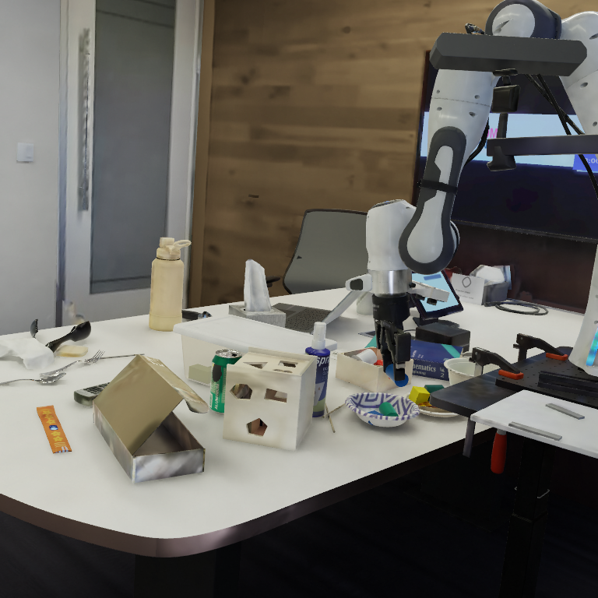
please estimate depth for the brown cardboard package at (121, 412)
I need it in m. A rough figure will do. 1.2 meters
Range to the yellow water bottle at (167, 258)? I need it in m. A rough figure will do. 2.0 meters
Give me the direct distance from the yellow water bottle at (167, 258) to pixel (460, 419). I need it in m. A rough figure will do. 0.9 meters
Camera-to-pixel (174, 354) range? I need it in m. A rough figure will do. 1.8 meters
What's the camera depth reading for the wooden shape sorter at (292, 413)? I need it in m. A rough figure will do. 1.3 meters
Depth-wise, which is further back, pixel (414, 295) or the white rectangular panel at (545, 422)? pixel (414, 295)
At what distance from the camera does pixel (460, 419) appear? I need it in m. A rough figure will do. 1.5 meters
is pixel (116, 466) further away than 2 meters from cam no
